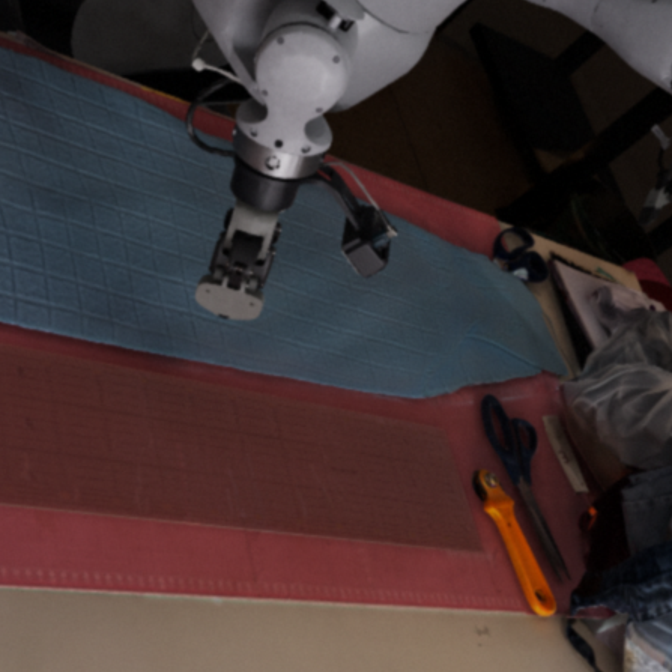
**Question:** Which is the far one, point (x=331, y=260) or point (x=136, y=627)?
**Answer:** point (x=331, y=260)

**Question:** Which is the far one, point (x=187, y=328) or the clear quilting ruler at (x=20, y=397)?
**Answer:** point (x=187, y=328)

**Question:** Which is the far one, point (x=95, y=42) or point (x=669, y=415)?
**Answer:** point (x=95, y=42)

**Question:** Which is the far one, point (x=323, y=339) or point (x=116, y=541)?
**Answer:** point (x=323, y=339)

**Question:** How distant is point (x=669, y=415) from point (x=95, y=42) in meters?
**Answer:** 1.01 metres

